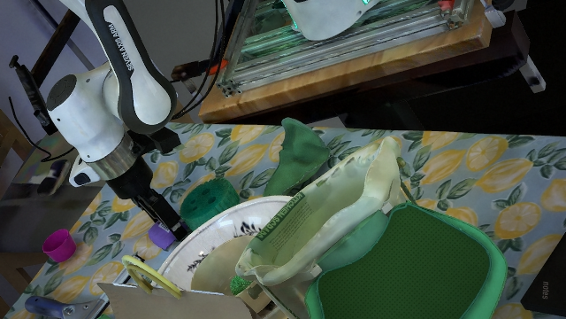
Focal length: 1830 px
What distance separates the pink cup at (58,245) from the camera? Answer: 3.37 meters
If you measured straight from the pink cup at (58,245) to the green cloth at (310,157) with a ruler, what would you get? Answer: 0.54 meters
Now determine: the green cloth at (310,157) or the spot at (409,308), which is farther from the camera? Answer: the green cloth at (310,157)
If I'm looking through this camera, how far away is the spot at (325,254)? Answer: 2.53 meters
